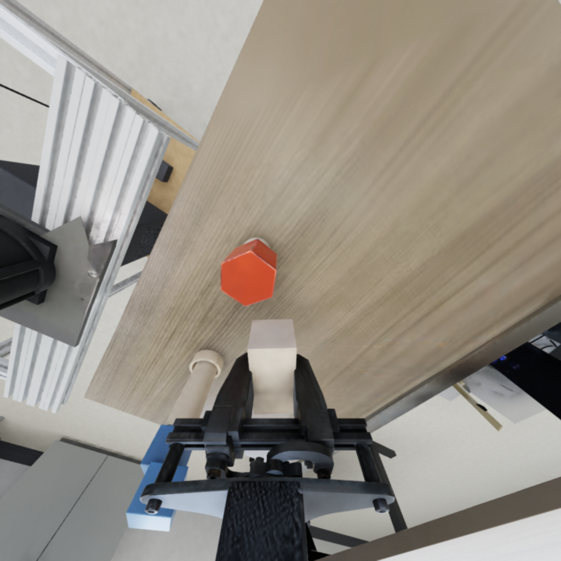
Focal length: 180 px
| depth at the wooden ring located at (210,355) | 24.4 cm |
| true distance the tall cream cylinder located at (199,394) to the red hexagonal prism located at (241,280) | 16.3 cm |
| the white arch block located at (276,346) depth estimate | 10.8 cm |
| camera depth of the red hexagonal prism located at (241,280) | 12.9 cm |
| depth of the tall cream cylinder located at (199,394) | 20.3 cm |
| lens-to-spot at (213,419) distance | 8.6 cm |
